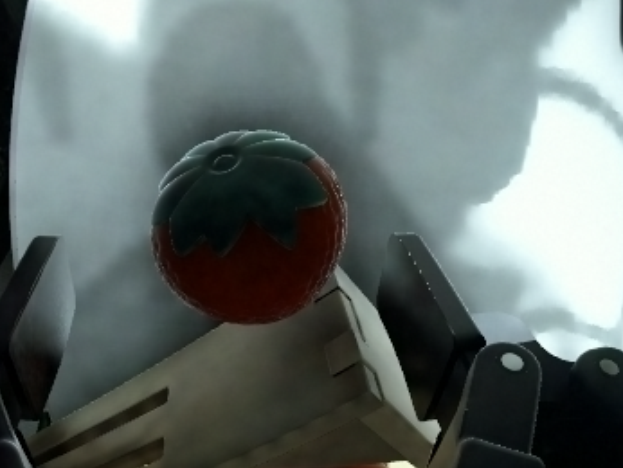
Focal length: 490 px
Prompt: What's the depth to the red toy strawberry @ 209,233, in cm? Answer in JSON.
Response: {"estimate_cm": 9.2}

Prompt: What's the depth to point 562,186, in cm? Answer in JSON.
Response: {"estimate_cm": 15.3}

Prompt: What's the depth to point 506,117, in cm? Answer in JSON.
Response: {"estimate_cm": 13.6}

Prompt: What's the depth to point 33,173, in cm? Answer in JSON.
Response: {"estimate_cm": 11.9}

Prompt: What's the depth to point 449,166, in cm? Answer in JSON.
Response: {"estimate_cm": 14.1}

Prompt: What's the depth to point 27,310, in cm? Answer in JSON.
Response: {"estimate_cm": 7.5}

